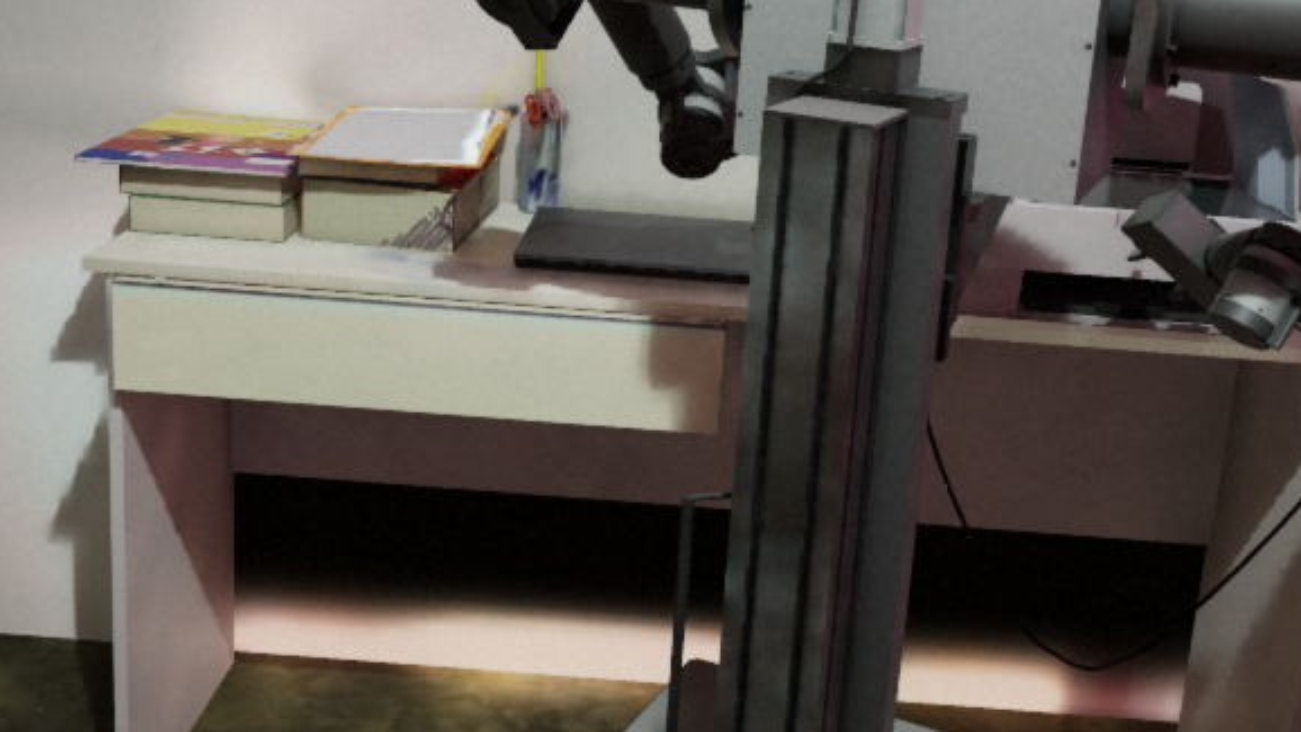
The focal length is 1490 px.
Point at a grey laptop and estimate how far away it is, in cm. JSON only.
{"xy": [712, 244], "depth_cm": 185.1}
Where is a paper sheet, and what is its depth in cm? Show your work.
Pixel: (392, 127)
Edge pixels: (321, 136), (486, 136)
Span in pixels = 486 - 321 = 165 px
Physical span ≈ 20.1 cm
Distance = focal length * physical span / span in pixels = 1490 * 20.1 / 165 = 181.5 cm
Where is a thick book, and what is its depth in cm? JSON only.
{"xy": [282, 219], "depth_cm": 178.7}
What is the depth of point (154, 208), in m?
1.787
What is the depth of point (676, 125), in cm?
154.3
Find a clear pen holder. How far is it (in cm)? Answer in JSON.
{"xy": [543, 176], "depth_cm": 200.0}
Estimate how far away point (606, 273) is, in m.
1.752
